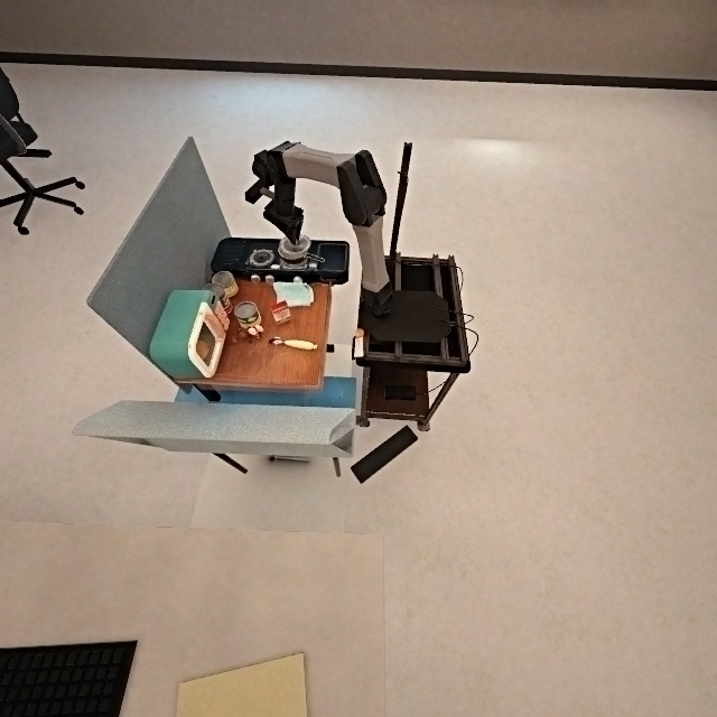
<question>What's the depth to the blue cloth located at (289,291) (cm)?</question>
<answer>approximately 101.9 cm</answer>
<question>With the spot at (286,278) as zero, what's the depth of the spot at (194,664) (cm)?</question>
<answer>approximately -49.7 cm</answer>
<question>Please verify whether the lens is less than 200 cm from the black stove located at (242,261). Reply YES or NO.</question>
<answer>YES</answer>
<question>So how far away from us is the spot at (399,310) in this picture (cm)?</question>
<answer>approximately 96.4 cm</answer>
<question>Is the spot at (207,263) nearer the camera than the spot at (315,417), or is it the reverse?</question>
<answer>the spot at (315,417)</answer>
